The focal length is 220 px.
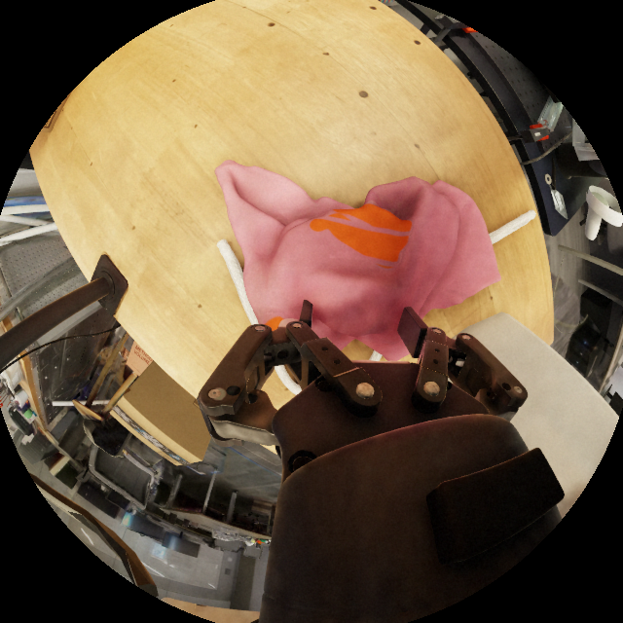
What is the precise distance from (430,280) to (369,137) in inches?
5.95

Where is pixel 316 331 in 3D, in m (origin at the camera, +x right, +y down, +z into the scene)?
(0.004, 0.015, 0.170)

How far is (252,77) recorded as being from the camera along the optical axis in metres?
0.14

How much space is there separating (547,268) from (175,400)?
100.3cm

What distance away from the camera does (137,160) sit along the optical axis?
170 mm

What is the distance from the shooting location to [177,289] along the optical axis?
0.787 feet

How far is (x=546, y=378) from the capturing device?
128 millimetres

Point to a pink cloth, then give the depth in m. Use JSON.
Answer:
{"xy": [363, 283], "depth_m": 0.134}

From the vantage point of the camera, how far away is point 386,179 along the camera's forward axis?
18.7 centimetres

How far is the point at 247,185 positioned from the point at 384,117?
0.508 feet

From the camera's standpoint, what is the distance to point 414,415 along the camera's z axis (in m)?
0.07

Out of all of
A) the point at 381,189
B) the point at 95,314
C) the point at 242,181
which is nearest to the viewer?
the point at 381,189

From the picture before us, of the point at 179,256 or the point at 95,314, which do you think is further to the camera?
the point at 95,314

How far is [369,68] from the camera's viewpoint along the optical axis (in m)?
0.13

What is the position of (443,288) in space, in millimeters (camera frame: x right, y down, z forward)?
(135, -23, 202)

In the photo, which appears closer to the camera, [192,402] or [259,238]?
[259,238]

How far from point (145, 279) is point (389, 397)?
0.30 m

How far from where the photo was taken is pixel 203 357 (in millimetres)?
281
